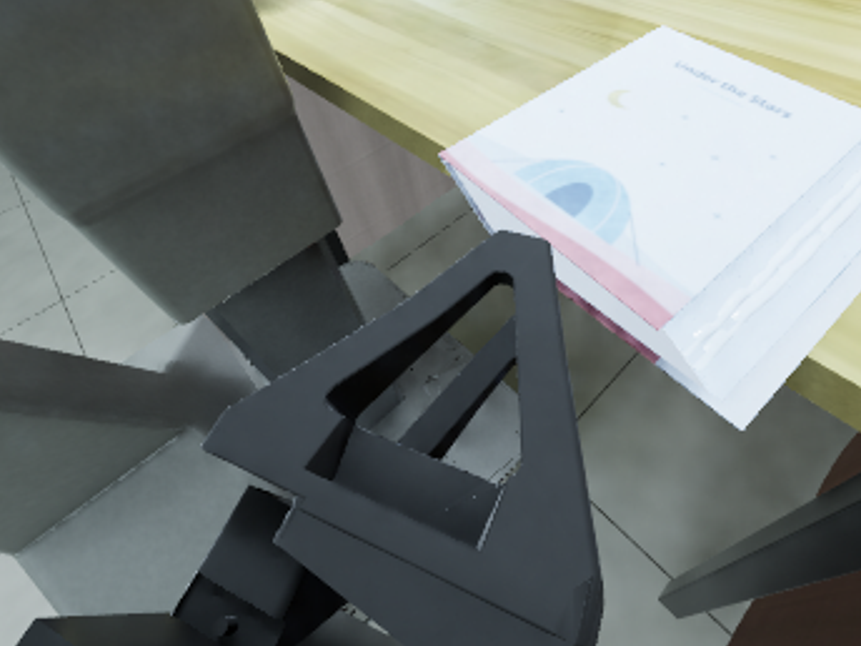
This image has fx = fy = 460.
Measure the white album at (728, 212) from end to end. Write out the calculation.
Real span ≈ 17.5 cm
Edge pixels: (570, 78), (844, 310)
Span in pixels = √((844 − 570)² + (310 − 78)²) = 359 px
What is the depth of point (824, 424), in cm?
86.0
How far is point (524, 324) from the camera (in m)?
0.10
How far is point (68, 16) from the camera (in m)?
0.22
